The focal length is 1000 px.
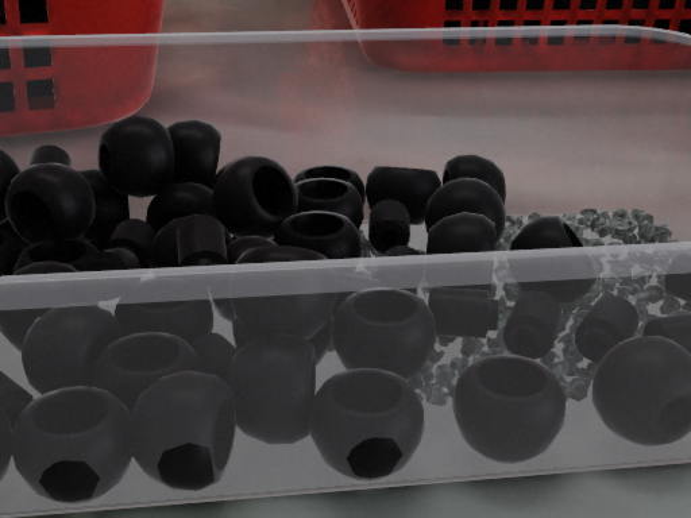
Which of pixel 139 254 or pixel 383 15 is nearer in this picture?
pixel 139 254

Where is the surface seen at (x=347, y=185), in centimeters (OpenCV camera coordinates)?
(0.0, -1.6, 21.8)

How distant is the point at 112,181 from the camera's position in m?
0.212

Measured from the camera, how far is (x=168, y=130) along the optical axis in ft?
0.736

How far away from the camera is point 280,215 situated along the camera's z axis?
0.206 metres

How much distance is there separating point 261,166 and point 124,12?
11.2 cm

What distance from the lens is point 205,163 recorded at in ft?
0.726

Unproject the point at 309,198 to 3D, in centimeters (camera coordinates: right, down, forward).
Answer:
(-0.8, -1.3, 21.1)

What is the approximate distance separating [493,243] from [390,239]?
34 mm

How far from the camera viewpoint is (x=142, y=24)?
300 millimetres

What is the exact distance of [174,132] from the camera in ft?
0.729

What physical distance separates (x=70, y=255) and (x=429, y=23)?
0.634 ft

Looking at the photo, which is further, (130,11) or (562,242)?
(130,11)

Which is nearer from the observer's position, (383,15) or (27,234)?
(27,234)

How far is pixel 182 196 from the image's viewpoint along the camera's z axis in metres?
0.212

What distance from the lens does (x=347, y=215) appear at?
21.2cm

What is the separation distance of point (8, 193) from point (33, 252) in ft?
0.048
